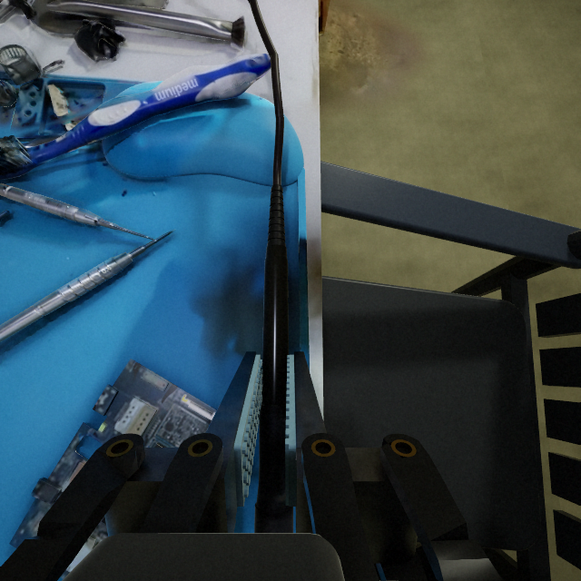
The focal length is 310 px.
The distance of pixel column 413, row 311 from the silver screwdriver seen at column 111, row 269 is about 45 cm.
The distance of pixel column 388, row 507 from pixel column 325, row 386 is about 40 cm.
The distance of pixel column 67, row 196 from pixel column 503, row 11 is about 187 cm.
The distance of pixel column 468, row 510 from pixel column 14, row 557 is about 55 cm.
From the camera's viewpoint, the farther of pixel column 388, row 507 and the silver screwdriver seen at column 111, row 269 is the silver screwdriver seen at column 111, row 269.
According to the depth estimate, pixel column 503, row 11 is 130 cm from the camera.
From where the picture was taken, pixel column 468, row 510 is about 44 cm away.
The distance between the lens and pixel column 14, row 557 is 5 cm.
